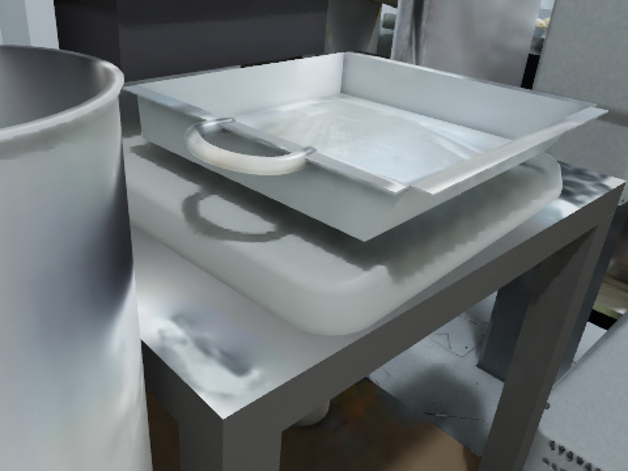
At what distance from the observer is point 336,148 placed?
0.48 metres

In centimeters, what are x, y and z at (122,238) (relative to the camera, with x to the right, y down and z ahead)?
(-8.1, 0.1, 23.7)

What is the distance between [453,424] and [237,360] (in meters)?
0.74

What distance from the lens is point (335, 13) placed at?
1.33 m

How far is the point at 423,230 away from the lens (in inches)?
15.69

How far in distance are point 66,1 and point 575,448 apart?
0.80m

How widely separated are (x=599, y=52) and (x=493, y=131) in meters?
0.33

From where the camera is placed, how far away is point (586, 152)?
2.704ft

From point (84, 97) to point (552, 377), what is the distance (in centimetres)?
62.5

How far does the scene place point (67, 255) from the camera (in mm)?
200

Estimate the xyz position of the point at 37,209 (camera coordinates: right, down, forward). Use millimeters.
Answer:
(-91, -8, 183)

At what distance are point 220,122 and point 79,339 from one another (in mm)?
198

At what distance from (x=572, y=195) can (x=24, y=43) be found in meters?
0.52

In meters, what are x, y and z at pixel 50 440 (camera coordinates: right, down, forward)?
(-0.105, 0.082, 0.222)

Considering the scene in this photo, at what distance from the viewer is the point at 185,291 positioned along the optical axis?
35.9cm

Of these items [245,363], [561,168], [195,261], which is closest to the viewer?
[245,363]

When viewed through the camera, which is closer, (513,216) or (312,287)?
(312,287)

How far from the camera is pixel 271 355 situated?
0.31 m

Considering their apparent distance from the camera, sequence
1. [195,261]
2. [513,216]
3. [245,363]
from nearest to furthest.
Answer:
[245,363] → [195,261] → [513,216]

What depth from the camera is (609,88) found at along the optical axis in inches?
30.40

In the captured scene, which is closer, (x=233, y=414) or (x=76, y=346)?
(x=76, y=346)

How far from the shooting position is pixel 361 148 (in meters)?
0.48

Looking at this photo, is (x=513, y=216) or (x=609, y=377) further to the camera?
(x=609, y=377)
